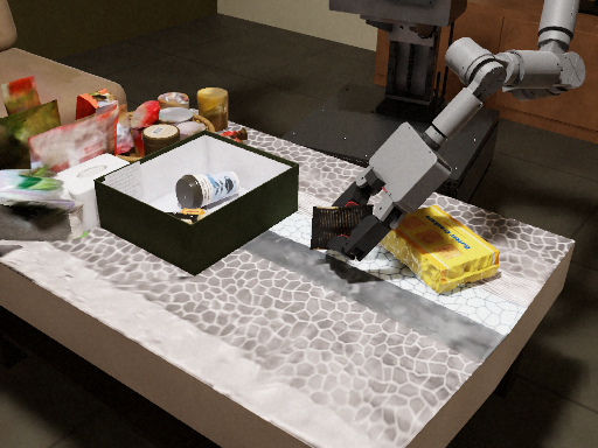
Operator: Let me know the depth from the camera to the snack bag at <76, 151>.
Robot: Approx. 5.1 feet
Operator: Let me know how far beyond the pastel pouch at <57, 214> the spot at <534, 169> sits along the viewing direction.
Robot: Approx. 4.3 feet
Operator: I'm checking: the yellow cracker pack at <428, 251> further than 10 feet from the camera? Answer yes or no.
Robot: No
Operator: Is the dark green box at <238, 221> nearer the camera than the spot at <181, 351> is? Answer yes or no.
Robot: No
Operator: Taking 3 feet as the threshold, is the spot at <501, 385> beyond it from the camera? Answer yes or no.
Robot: Yes
